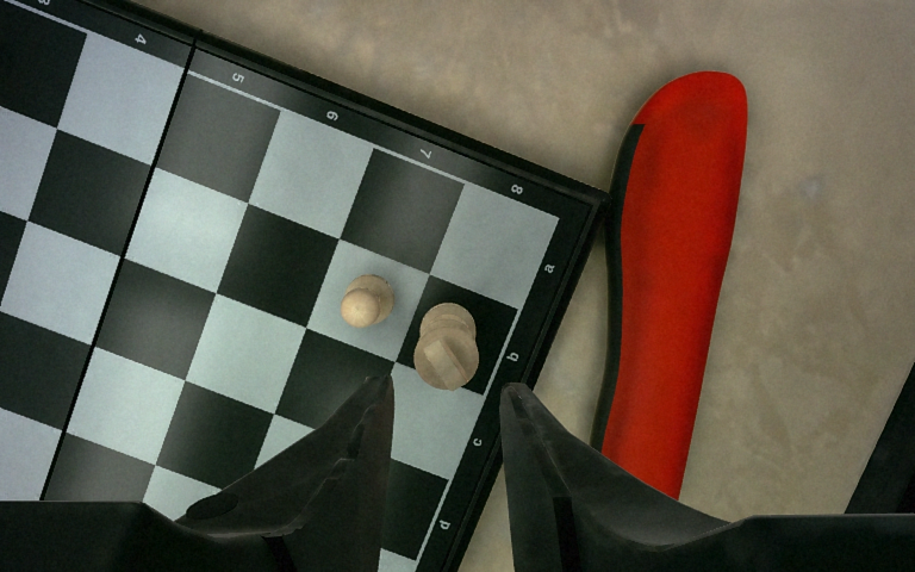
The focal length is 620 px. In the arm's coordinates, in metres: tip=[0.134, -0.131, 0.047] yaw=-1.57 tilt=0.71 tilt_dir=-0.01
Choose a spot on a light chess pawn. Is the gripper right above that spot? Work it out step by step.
Light chess pawn: pixel (374, 303)
Spot straight below the gripper: (445, 369)
Gap right in the picture ≈ -0.021 m
Gap up in the picture ≈ 0.013 m
Picture right, in the arm's axes = (cos(yaw), sin(yaw)) = (cos(-1.57), sin(-1.57)) = (0.001, -1.000)
Picture up, in the arm's axes = (-sin(yaw), cos(yaw)) = (1.000, 0.001)
Move = gap right × picture right + gap up × picture up = -0.021 × (0.001, -1.000) + 0.013 × (1.000, 0.001) = (0.013, 0.021) m
Target = tip + move = (0.134, -0.131) + (0.013, 0.021) = (0.147, -0.110) m
Length of the move = √(0.013² + 0.021²) = 0.025 m
Lined up (within 0.02 m)? 0.025 ≥ 0.02, so no
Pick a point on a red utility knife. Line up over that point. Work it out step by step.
Red utility knife: pixel (646, 322)
Spot straight below the gripper: (445, 369)
Gap right in the picture ≈ 0.066 m
Gap up in the picture ≈ 0.002 m
Picture right, in the arm's axes = (cos(yaw), sin(yaw)) = (cos(-1.57), sin(-1.57)) = (0.001, -1.000)
Picture up, in the arm's axes = (-sin(yaw), cos(yaw)) = (1.000, 0.001)
Move = gap right × picture right + gap up × picture up = 0.066 × (0.001, -1.000) + 0.002 × (1.000, 0.001) = (0.002, -0.066) m
Target = tip + move = (0.134, -0.131) + (0.002, -0.066) = (0.136, -0.197) m
Length of the move = √(0.002² + (-0.066)²) = 0.066 m
Lined up before the move (within 0.02 m)? 0.066 ≥ 0.02, so no
